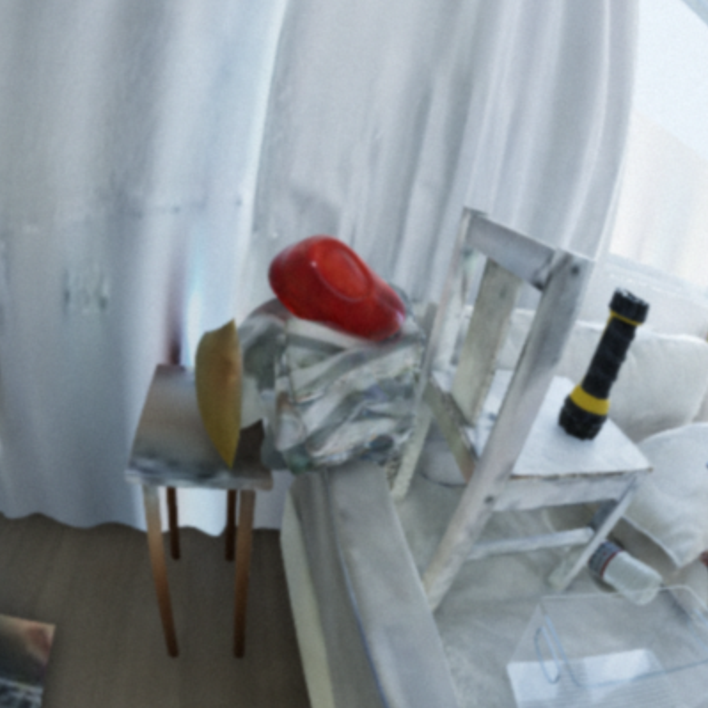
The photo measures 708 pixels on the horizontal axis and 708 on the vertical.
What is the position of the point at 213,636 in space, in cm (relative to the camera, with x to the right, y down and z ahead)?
(-30.0, 62.4, 79.1)

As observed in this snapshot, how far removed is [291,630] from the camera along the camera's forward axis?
0.855 m

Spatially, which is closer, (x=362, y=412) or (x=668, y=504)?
(x=362, y=412)

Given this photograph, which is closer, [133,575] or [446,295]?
[446,295]

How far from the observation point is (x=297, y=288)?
588 mm

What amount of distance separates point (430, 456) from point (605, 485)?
358 millimetres

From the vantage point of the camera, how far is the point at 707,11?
936mm

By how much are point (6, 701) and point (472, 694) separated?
840 mm

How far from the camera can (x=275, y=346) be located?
558mm

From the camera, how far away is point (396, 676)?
0.279m

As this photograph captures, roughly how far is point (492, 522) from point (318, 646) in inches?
14.56

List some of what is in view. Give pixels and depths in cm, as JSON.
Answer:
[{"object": "black yellow torch", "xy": [616, 334], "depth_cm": 48.7}, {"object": "clear tray", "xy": [604, 648], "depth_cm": 44.6}, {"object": "white chair", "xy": [519, 437], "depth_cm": 42.3}]

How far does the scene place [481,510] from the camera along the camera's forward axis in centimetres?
46.7

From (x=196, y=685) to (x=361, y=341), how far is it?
76.1cm

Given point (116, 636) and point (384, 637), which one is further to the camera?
point (116, 636)

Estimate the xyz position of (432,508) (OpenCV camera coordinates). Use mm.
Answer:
(140, 276, 743)

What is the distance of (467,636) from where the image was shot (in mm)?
503

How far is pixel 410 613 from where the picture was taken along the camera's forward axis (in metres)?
0.350
